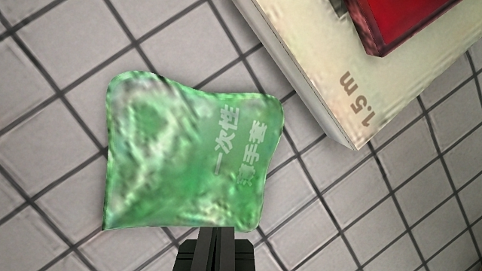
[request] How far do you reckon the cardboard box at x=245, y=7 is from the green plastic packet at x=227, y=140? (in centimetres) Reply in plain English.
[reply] distance from the cardboard box at x=245, y=7 to the green plastic packet at x=227, y=140 is roughly 7 centimeters
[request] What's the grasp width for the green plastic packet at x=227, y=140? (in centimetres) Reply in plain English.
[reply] Side to side, the width of the green plastic packet at x=227, y=140 is about 10 centimeters.
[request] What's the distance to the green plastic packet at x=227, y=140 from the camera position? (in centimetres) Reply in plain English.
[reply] From where the picture was taken, the green plastic packet at x=227, y=140 is about 27 centimeters away.
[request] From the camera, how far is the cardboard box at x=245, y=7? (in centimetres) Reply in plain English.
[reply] The cardboard box at x=245, y=7 lies at roughly 25 centimeters from the camera.
